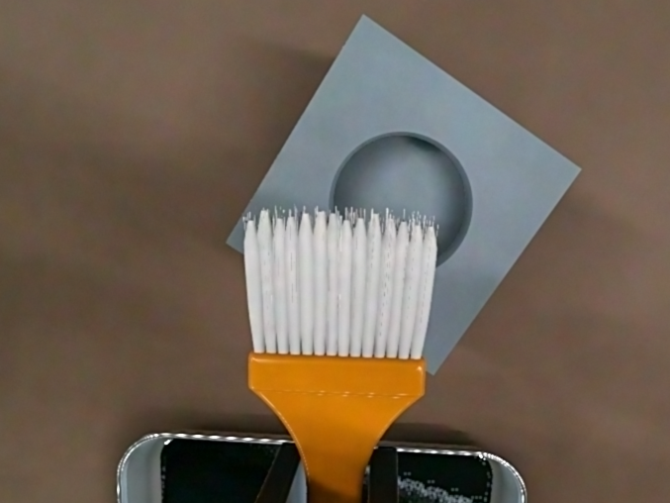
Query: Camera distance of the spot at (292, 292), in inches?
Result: It's roughly 5.3 inches from the lens.
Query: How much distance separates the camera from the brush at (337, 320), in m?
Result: Somewhere near 0.135 meters.
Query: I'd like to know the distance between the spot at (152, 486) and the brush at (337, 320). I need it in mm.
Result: Roughly 225 millimeters in a straight line.
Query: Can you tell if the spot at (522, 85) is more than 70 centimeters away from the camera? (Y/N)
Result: N
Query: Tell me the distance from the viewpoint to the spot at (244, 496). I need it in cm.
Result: It's about 30.5 centimeters away.
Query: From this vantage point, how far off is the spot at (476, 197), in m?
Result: The spot at (476, 197) sits about 0.196 meters away.
